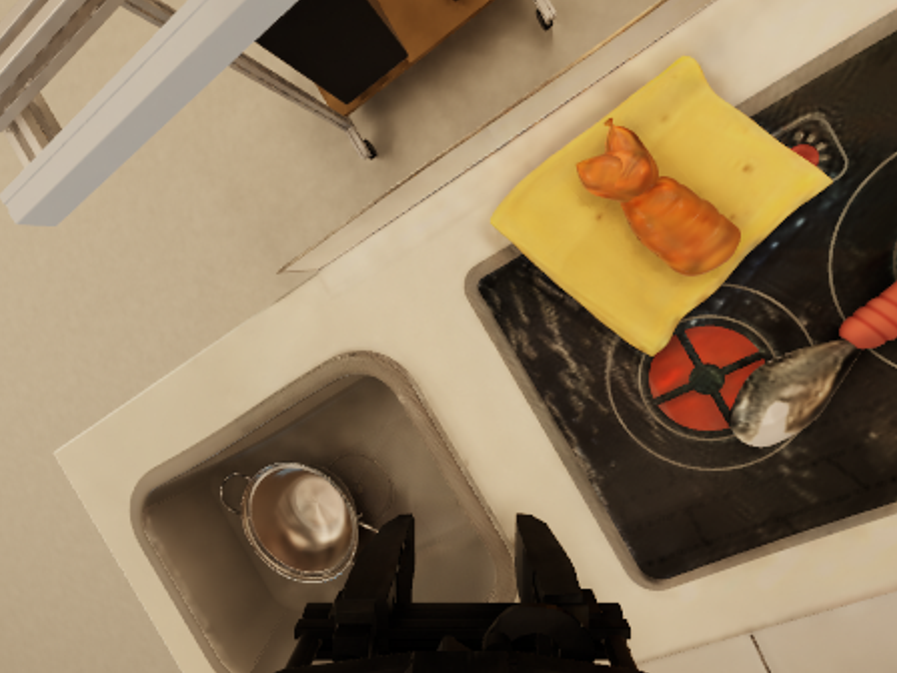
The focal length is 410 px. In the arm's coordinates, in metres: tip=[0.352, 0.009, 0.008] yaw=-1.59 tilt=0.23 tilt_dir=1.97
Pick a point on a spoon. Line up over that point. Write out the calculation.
Spoon: pixel (779, 415)
Going straight down, the gripper lands at: (490, 464)
Offset right in the image ≈ 0.132 m
Offset up in the image ≈ 0.046 m
Image right, in the arm's axes = (cos(yaw), sin(yaw)) = (cos(-1.59), sin(-1.59)) = (-0.019, -1.000)
Image up, in the arm's axes = (-sin(yaw), cos(yaw)) = (1.000, -0.019)
Move = offset right * image right + offset up * image up = 0.132 * (-0.019, -1.000) + 0.046 * (1.000, -0.019) = (0.043, -0.133) m
New position = tip + move = (0.352, 0.009) + (0.043, -0.133) = (0.395, -0.124) m
Distance to move = sqrt(0.043^2 + (-0.133)^2) = 0.140 m
Lined up before moving (within 0.02 m)? 0.140 >= 0.02, so no
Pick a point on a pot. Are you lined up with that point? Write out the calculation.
Pot: pixel (295, 529)
Going straight down, the gripper lands at: (490, 464)
Offset right in the image ≈ -0.172 m
Offset up in the image ≈ -0.110 m
Image right, in the arm's axes = (cos(yaw), sin(yaw)) = (cos(-1.59), sin(-1.59)) = (-0.019, -1.000)
Image up, in the arm's axes = (-sin(yaw), cos(yaw)) = (1.000, -0.019)
Move = offset right * image right + offset up * image up = -0.172 * (-0.019, -1.000) + (-0.110) * (1.000, -0.019) = (-0.107, 0.174) m
New position = tip + move = (0.352, 0.009) + (-0.107, 0.174) = (0.245, 0.183) m
Distance to move = sqrt((-0.107)^2 + 0.174^2) = 0.204 m
Lined up (within 0.02 m)? 0.204 >= 0.02, so no
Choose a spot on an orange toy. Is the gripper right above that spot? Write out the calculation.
Orange toy: pixel (659, 203)
Going straight down, the gripper lands at: (490, 464)
Offset right in the image ≈ 0.074 m
Offset up in the image ≈ 0.137 m
Image right, in the arm's axes = (cos(yaw), sin(yaw)) = (cos(-1.59), sin(-1.59)) = (-0.019, -1.000)
Image up, in the arm's axes = (-sin(yaw), cos(yaw)) = (1.000, -0.019)
Move = offset right * image right + offset up * image up = 0.074 * (-0.019, -1.000) + 0.137 * (1.000, -0.019) = (0.136, -0.077) m
New position = tip + move = (0.352, 0.009) + (0.136, -0.077) = (0.488, -0.068) m
Distance to move = sqrt(0.136^2 + (-0.077)^2) = 0.156 m
Lined up (within 0.02 m)? 0.156 >= 0.02, so no
